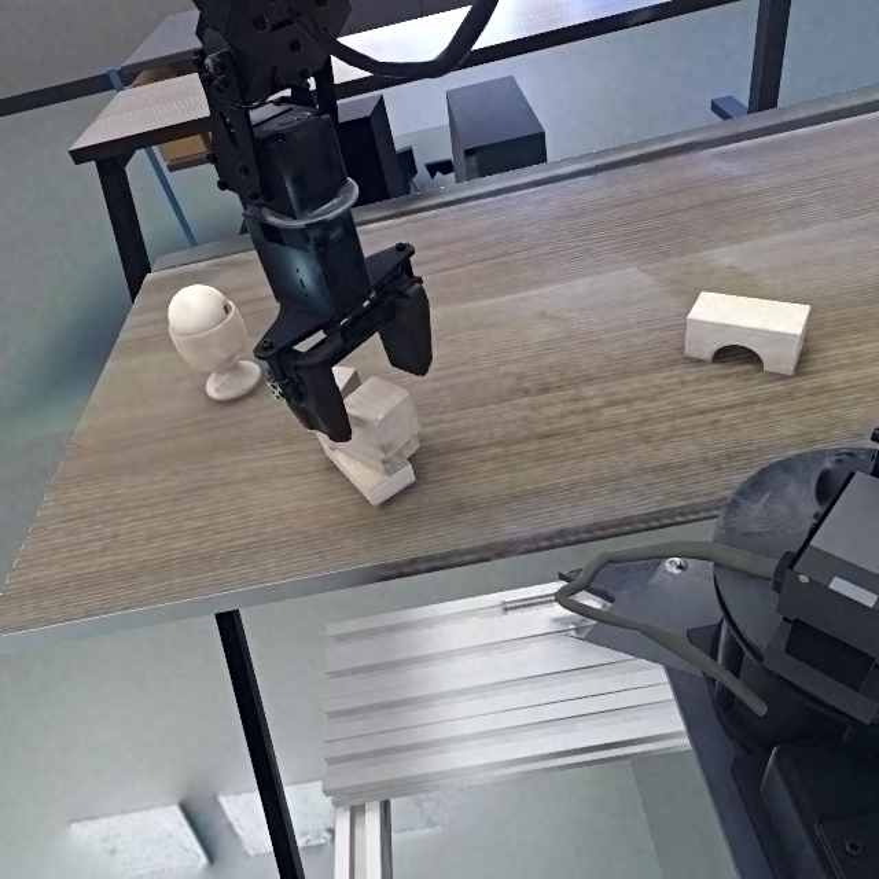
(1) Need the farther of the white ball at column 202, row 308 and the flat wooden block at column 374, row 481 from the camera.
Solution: The white ball
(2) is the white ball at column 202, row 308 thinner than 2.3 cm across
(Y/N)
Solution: N
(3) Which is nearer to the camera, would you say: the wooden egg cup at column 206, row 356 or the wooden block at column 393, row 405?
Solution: The wooden block
